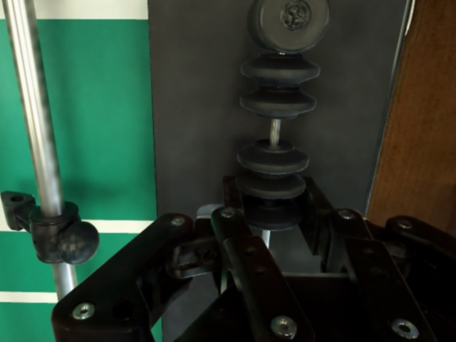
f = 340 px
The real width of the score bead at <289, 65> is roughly 1.3 centimetres.
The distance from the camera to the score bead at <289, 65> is 12.7 centimetres.
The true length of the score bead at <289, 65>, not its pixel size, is 3.0 centimetres.
